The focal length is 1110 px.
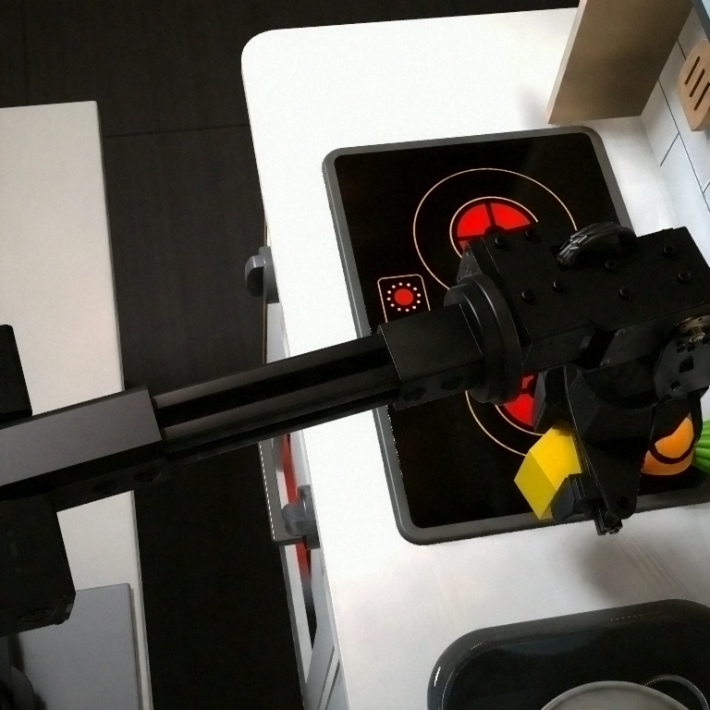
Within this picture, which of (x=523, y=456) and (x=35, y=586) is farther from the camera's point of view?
(x=523, y=456)

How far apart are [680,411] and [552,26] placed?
1.394 ft

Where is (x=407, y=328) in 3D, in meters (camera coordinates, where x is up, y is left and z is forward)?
(0.009, -0.018, 0.387)

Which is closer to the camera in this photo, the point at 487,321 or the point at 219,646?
the point at 487,321

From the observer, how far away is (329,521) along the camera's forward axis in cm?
62.1

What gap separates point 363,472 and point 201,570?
1.903 feet

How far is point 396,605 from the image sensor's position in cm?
60.1

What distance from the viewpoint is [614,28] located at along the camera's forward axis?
27.42 inches

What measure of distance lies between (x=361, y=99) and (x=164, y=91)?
0.769m

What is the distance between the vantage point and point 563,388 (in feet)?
1.759

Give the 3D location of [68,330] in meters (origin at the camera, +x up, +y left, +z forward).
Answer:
(0.018, 0.207, 0.805)

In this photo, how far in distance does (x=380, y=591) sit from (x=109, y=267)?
1.179 feet

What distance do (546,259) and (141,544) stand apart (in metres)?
0.866

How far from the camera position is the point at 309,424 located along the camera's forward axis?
15.28 inches

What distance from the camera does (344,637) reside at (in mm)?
591

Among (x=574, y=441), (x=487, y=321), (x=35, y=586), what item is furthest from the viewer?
(x=574, y=441)

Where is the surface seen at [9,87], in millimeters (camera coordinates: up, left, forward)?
(351, 453, 1457)

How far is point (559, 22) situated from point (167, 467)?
572 millimetres

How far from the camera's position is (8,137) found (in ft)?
2.897

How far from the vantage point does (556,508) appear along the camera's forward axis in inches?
21.36

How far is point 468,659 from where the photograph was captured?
23.10 inches

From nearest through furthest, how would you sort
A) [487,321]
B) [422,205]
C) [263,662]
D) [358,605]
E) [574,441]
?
[487,321] < [574,441] < [358,605] < [422,205] < [263,662]

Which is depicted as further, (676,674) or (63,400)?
(63,400)
